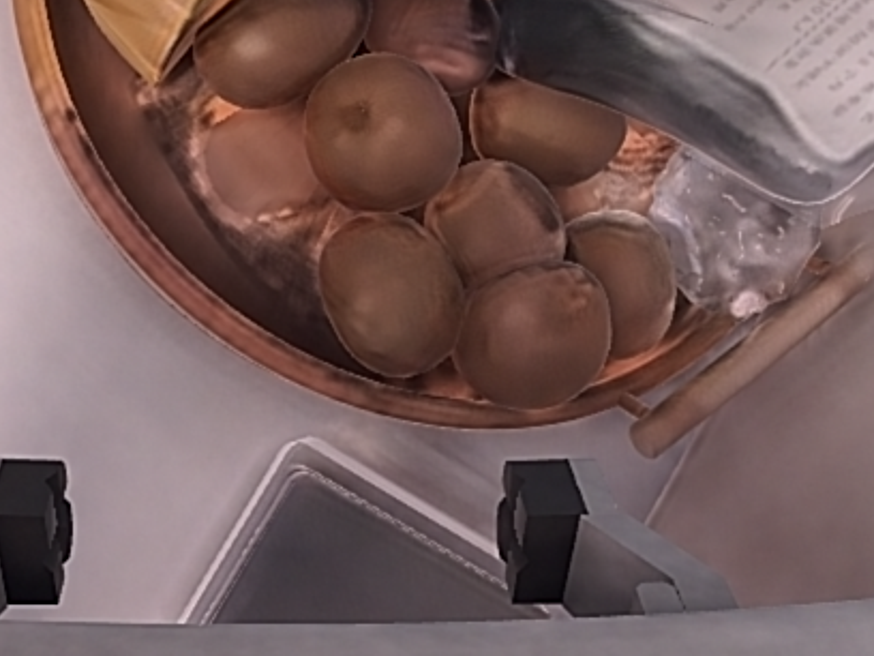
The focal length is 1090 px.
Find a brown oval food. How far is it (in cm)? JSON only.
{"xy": [397, 136], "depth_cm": 28.2}
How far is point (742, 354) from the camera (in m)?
0.303
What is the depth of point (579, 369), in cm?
30.2
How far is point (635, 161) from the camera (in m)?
0.353
